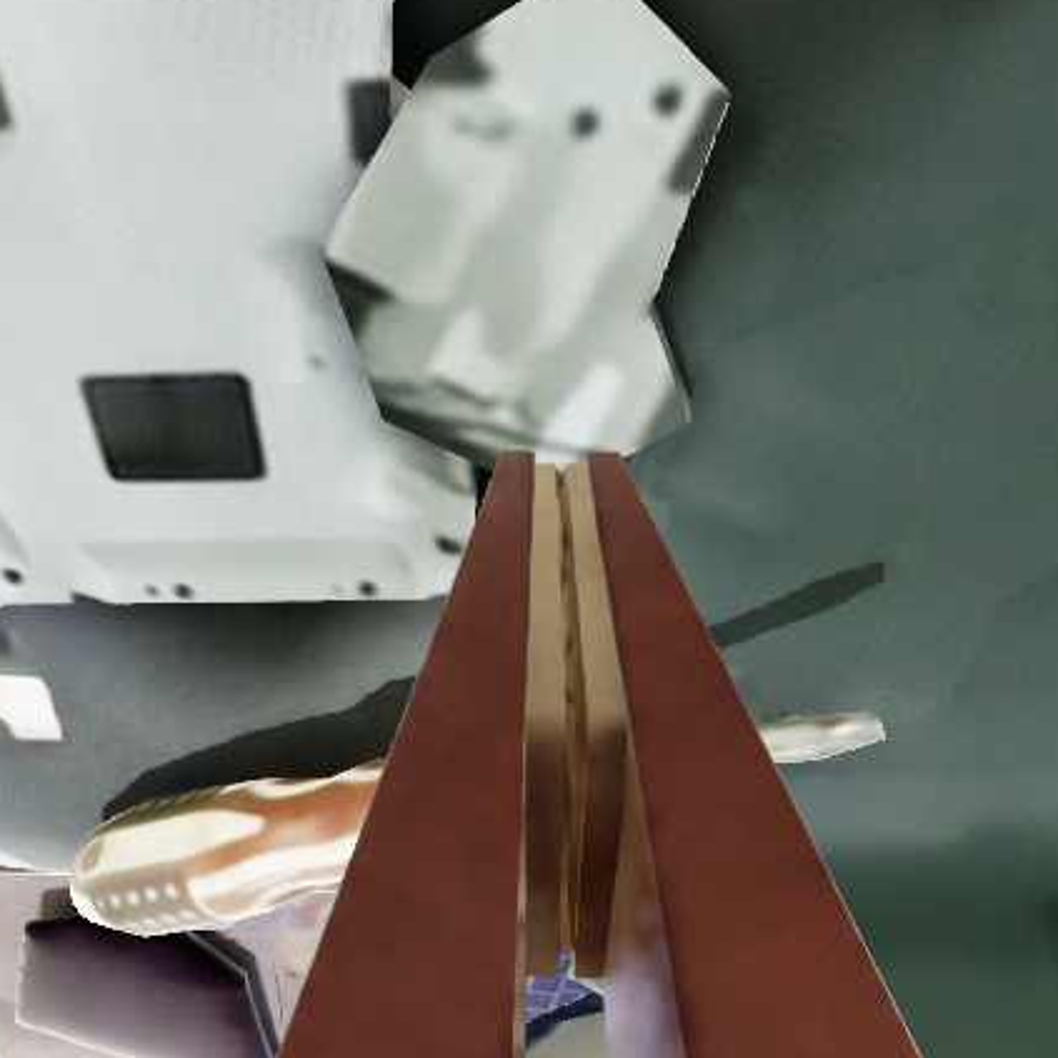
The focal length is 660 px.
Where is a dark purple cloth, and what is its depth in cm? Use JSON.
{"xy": [103, 994], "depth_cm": 45.3}
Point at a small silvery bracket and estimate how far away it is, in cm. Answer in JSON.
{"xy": [471, 278], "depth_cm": 10.1}
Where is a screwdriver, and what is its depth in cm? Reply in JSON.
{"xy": [183, 831], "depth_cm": 15.8}
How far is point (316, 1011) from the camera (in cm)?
2.0
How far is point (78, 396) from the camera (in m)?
0.115
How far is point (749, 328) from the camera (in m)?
0.113
